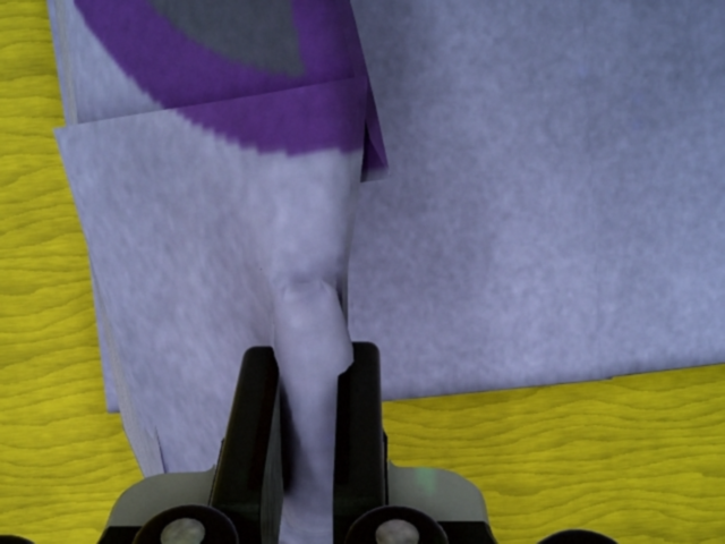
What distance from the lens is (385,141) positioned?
235mm

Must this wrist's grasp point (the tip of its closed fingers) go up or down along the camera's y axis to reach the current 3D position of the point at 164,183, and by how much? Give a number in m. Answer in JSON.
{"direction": "up", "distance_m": 0.036}

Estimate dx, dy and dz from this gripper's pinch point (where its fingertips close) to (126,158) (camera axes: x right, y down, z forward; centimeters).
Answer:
(-3.5, -4.1, 1.4)

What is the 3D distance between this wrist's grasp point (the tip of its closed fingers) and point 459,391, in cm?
12.0

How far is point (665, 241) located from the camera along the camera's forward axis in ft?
0.79

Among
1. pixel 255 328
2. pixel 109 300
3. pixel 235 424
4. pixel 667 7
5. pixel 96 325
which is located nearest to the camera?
pixel 235 424

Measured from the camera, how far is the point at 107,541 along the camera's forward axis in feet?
0.33

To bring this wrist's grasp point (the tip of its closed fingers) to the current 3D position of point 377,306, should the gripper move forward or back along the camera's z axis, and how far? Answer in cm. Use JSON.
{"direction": "forward", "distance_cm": 10.7}

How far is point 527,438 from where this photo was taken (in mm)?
259

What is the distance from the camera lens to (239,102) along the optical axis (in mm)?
133

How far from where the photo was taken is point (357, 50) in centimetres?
12.6

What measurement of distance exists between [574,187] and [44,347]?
0.17 metres

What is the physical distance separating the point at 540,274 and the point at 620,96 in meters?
0.06

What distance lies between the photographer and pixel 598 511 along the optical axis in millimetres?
264

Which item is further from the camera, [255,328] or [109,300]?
[109,300]

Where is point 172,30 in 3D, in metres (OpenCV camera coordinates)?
(-0.034, -0.043, 0.147)

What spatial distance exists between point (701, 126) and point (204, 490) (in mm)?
186

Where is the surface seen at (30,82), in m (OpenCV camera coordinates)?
(-0.094, -0.054, 0.235)

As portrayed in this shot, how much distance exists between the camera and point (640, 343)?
0.814 feet

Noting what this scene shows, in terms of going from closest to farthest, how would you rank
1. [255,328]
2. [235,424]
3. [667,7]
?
1. [235,424]
2. [255,328]
3. [667,7]

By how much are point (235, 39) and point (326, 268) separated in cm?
4.2

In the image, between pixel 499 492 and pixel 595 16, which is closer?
pixel 595 16

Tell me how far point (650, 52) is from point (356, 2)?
0.272ft

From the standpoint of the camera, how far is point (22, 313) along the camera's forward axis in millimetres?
249

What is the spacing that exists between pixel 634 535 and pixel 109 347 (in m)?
0.17

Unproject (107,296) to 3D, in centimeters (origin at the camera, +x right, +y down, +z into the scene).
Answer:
(-5.3, 0.5, 17.1)

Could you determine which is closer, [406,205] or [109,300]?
[109,300]
